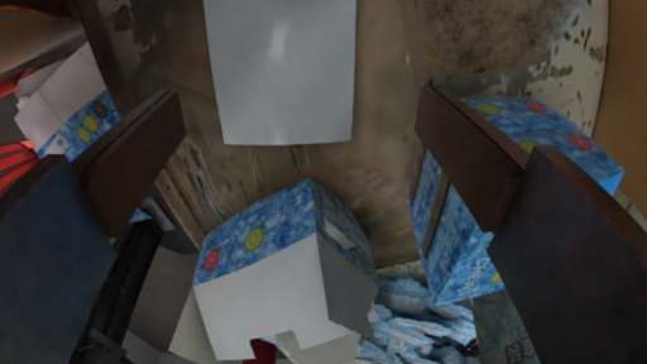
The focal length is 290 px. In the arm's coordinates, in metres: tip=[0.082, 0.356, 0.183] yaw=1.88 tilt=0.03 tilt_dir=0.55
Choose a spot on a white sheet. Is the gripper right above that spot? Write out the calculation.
White sheet: at (254, 48)
Going straight down, the gripper lands at: (298, 24)
Offset right in the image ≈ -0.044 m
Offset up in the image ≈ -0.024 m
Image right, in the arm's axes = (cos(yaw), sin(yaw)) = (cos(1.88), sin(1.88)) = (-0.304, 0.953)
Image up, in the arm's axes = (-sin(yaw), cos(yaw)) = (-0.953, -0.304)
Move = offset right · image right + offset up · image up = -0.044 · (-0.304, 0.953) + (-0.024) · (-0.953, -0.304) = (0.036, -0.035) m
New position = tip + move = (0.082, 0.356) + (0.036, -0.035) = (0.118, 0.321) m
Distance to move = √(0.036² + (-0.035)²) = 0.050 m
Lined up (within 0.02 m)? 0.050 ≥ 0.02, so no
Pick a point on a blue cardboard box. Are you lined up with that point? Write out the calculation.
Blue cardboard box: at (316, 305)
Going straight down, the gripper lands at: (298, 24)
Offset right in the image ≈ 0.013 m
Offset up in the image ≈ -0.240 m
Image right, in the arm's axes = (cos(yaw), sin(yaw)) = (cos(1.88), sin(1.88)) = (-0.304, 0.953)
Image up, in the arm's axes = (-sin(yaw), cos(yaw)) = (-0.953, -0.304)
Move = offset right · image right + offset up · image up = 0.013 · (-0.304, 0.953) + (-0.240) · (-0.953, -0.304) = (0.225, 0.085) m
New position = tip + move = (0.082, 0.356) + (0.225, 0.085) = (0.307, 0.441) m
Distance to move = √(0.225² + 0.085²) = 0.241 m
Lined up (within 0.02 m)? 0.241 ≥ 0.02, so no
